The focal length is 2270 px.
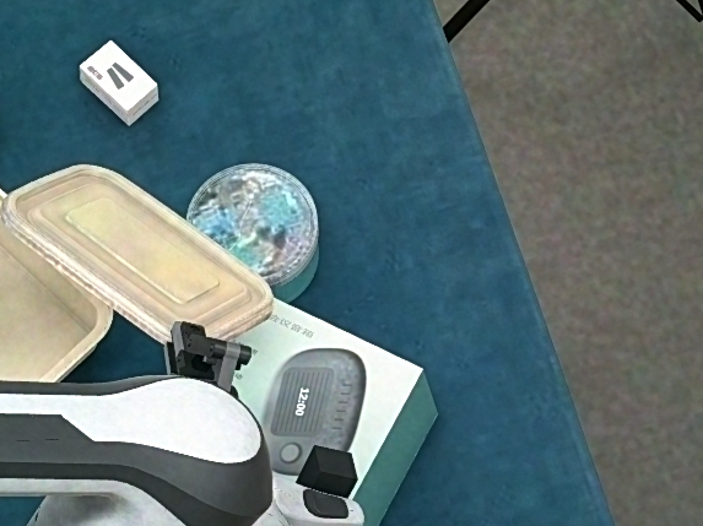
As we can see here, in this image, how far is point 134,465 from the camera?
3.779 ft

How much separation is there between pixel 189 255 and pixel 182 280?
37 mm

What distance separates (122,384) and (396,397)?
1.524 feet

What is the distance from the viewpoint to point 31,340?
1.76 m

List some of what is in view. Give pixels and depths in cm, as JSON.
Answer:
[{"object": "small white box", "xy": [115, 81], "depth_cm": 181.8}]

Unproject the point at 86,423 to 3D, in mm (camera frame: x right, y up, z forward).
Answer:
(-135, -82, 1152)

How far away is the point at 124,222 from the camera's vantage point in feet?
5.20

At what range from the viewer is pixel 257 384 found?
5.382 ft

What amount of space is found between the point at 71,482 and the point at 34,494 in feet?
0.06

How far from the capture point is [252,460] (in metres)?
1.19

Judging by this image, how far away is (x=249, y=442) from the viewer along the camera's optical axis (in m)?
1.20

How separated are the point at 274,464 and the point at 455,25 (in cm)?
107.0

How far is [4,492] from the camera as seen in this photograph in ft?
3.68

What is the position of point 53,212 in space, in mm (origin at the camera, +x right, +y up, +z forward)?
(-205, 35, 1563)

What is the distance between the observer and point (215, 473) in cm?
117.3
